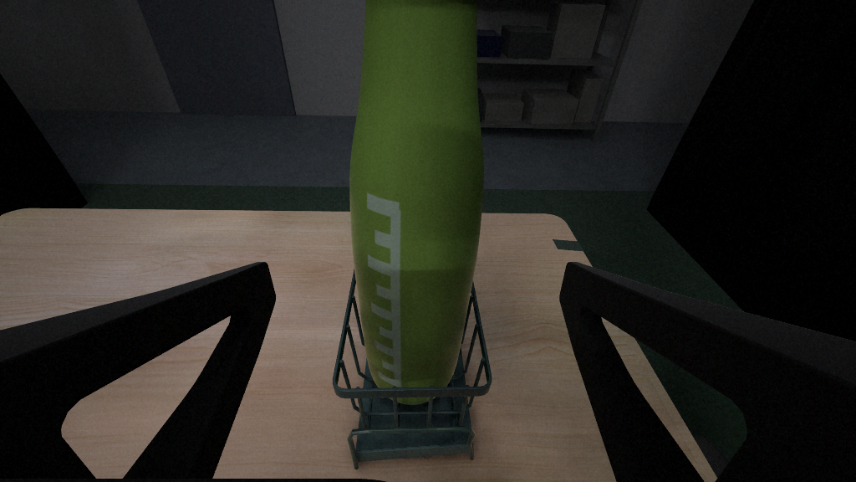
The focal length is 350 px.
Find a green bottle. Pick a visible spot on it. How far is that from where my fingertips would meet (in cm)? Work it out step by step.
Where the fingertips would meet: pixel (417, 280), depth ≈ 10.9 cm
Green bottle: pixel (389, 187), depth ≈ 14.5 cm
Forward = object depth - fingertip depth = 14.5 - 10.9 = 3.6 cm
Right of the fingertips ≈ -1.2 cm
Down from the fingertips ≈ -3.4 cm
Straight-line distance = √(forward² + right² + down²) = √(3.6² + (-1.2)² + (-3.4)²) = 5.1 cm
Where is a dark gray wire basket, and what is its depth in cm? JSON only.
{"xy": [453, 428], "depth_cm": 22.4}
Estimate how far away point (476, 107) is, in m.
0.145
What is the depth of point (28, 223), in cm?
47.9
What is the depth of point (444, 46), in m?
0.122
